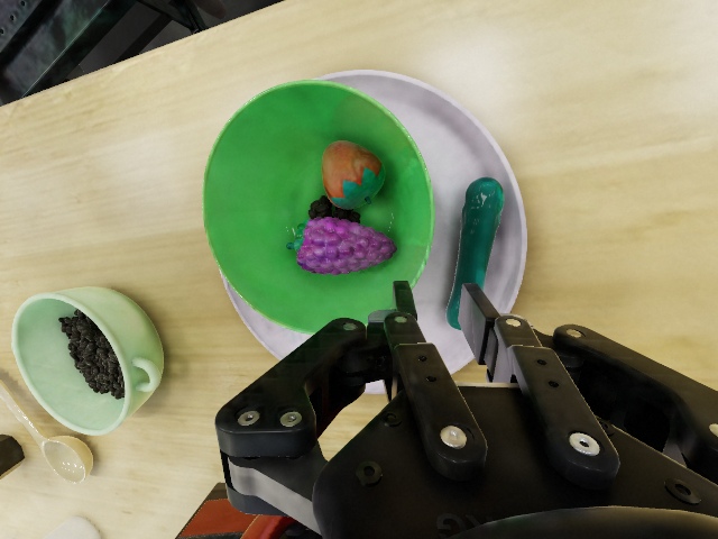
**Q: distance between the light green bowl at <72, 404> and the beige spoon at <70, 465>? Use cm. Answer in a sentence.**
The real-world distance between the light green bowl at <72, 404> and the beige spoon at <70, 465> is approximately 15.5 cm.

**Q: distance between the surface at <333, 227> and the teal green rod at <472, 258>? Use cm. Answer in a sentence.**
The real-world distance between the surface at <333, 227> and the teal green rod at <472, 258> is approximately 9.9 cm.

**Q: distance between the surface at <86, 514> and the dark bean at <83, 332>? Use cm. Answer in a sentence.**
The real-world distance between the surface at <86, 514> and the dark bean at <83, 332> is approximately 33.1 cm.

